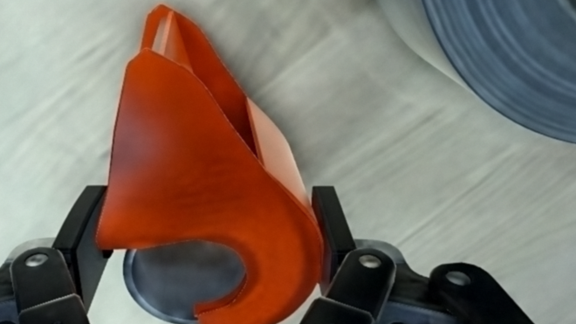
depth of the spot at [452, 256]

224 mm

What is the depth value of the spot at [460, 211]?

213 mm

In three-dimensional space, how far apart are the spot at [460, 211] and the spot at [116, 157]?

147 mm

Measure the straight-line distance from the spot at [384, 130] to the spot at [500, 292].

87 mm

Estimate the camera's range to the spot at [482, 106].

192 mm

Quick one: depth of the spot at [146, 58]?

108 mm

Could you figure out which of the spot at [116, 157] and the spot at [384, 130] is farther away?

the spot at [384, 130]

